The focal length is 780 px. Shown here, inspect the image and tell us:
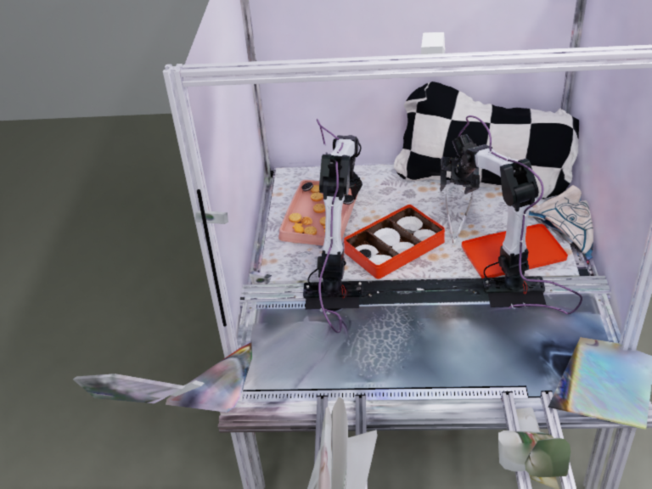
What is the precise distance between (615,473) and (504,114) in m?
1.339

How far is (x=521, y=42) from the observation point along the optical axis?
2.904 metres

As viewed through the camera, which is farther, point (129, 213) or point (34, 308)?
point (129, 213)

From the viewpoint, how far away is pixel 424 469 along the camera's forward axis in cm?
297.8

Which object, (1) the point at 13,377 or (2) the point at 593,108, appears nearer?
(2) the point at 593,108

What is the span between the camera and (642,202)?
7.379 feet

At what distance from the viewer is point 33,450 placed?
10.368 ft

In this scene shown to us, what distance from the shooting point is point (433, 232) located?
2843mm

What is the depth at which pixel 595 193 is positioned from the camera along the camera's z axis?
2.727 meters

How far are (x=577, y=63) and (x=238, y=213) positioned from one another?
50.98 inches

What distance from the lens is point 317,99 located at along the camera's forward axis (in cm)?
309.0

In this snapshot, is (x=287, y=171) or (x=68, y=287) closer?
(x=287, y=171)

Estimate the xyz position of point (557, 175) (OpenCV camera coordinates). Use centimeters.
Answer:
(87.3, -26.1, 293.1)

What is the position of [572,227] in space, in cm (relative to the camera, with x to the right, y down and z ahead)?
(87.9, -5.9, 276.9)

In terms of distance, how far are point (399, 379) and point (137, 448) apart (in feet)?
4.364

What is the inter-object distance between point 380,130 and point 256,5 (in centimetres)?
70.6

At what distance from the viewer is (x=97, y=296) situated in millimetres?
3852
